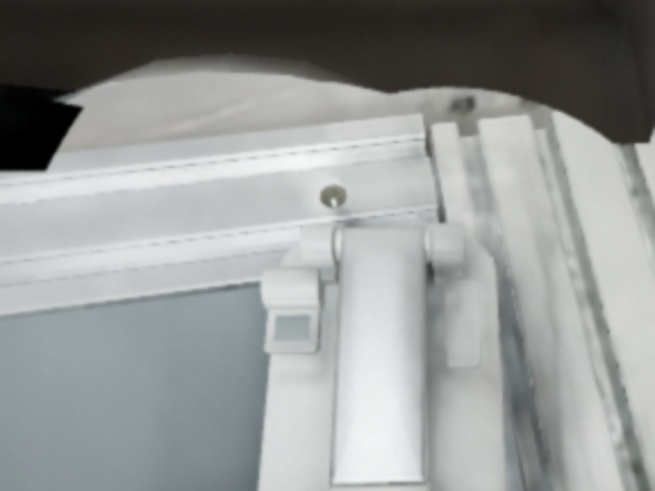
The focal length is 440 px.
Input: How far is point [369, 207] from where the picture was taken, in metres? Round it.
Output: About 0.16 metres.
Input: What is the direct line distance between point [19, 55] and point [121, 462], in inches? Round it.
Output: About 6 inches.
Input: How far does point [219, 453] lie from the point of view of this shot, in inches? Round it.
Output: About 5 inches.
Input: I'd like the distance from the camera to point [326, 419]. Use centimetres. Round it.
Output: About 12 centimetres.
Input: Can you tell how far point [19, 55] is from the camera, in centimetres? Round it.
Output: About 2 centimetres.
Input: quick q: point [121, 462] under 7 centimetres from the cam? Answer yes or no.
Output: No.
